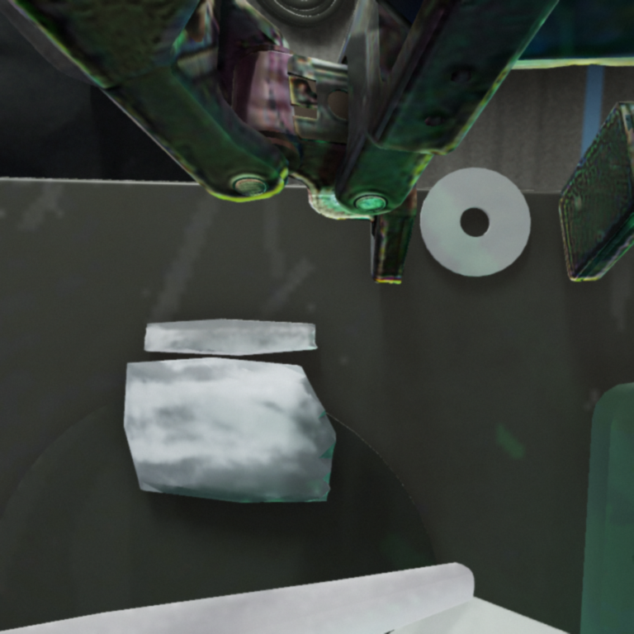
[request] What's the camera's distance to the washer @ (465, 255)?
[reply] 173 mm
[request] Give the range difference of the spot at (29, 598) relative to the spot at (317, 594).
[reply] 107 mm
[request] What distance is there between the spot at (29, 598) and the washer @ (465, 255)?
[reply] 133 mm
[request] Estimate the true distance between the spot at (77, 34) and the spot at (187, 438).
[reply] 102 mm
